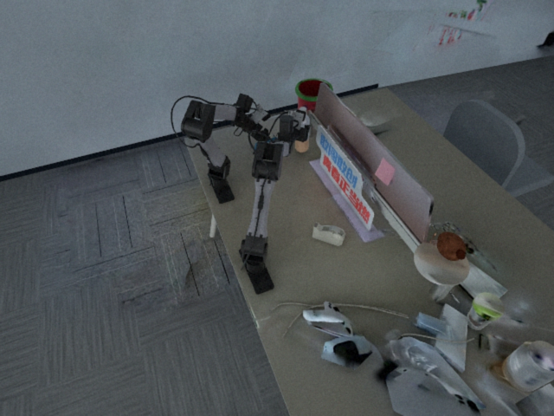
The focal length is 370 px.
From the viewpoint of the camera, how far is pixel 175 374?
1818mm

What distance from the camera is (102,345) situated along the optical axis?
1922 millimetres

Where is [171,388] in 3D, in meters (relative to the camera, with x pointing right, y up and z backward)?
(-0.508, -0.872, -1.775)

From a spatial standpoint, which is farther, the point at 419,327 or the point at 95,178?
the point at 95,178

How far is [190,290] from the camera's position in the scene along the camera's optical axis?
212.6cm

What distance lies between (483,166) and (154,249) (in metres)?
1.95

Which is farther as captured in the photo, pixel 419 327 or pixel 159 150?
pixel 159 150

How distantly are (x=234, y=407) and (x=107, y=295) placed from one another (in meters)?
0.97

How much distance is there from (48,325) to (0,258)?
65.7 centimetres

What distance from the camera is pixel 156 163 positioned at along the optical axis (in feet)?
9.44

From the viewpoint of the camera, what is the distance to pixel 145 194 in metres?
2.65

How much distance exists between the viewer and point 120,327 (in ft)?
6.52

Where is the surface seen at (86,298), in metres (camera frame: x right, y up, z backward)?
(-1.089, -0.518, -2.105)

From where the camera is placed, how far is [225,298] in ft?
6.86

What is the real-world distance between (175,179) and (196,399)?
1.55 metres

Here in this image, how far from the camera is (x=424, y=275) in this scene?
1.14 meters

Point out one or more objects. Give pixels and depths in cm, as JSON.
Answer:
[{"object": "translucent jar", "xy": [533, 354], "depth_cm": 97.5}, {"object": "pinkish-grey desk screen", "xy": [358, 139], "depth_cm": 142.6}, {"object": "white tape dispenser", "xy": [324, 230], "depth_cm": 142.7}, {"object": "small cup", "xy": [480, 314], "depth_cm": 109.2}, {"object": "pale blue charger", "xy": [423, 320], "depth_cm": 116.8}, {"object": "crumpled plastic bag", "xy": [434, 362], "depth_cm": 108.0}]

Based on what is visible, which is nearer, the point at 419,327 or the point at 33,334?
the point at 419,327
